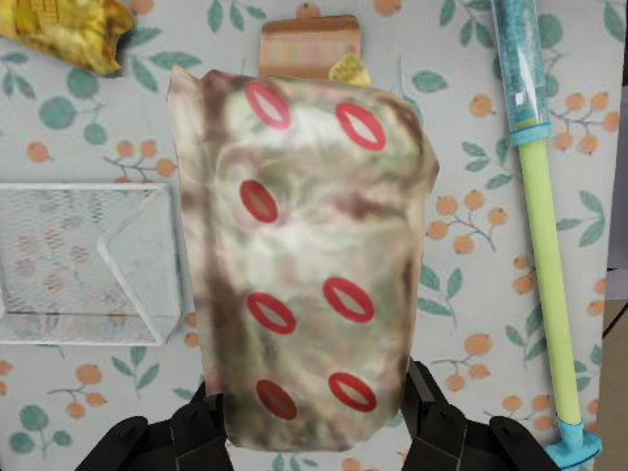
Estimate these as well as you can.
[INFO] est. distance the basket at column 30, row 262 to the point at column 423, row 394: 0.396 meters
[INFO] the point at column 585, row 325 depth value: 0.279 meters
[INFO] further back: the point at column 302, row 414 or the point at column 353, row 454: the point at column 353, row 454
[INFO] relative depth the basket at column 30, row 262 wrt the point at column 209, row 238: 0.196 meters
